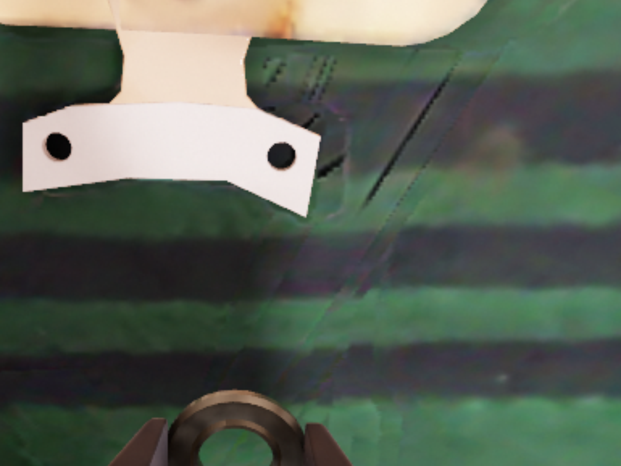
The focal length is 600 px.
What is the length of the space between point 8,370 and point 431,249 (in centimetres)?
12.4

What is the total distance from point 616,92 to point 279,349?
10.7cm

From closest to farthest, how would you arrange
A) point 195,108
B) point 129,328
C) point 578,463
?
point 195,108
point 129,328
point 578,463

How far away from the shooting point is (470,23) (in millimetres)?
147

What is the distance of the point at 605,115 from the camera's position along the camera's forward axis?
0.156 m

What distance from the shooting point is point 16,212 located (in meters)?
0.152

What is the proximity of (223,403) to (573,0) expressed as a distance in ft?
0.395

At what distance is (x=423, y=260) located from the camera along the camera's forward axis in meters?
0.165

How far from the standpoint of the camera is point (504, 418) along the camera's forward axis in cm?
18.3

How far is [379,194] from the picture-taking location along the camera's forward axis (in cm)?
15.8

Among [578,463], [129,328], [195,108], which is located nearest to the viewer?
[195,108]

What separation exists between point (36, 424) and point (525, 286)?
0.146 meters

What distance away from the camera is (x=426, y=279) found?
16.7cm

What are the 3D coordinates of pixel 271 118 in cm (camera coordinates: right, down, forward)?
(-1.0, -2.7, 14.5)

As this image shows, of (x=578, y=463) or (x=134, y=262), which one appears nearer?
(x=134, y=262)

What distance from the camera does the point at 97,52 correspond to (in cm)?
14.1

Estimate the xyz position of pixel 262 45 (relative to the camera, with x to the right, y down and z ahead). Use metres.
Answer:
(-0.012, -0.044, 0.144)

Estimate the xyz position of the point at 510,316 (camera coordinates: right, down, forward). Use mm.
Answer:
(54, 23, 172)

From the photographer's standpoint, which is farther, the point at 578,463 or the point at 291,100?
the point at 578,463

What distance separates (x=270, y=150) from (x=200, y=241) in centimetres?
3.0

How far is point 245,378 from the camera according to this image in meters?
0.173

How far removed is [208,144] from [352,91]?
0.037 meters
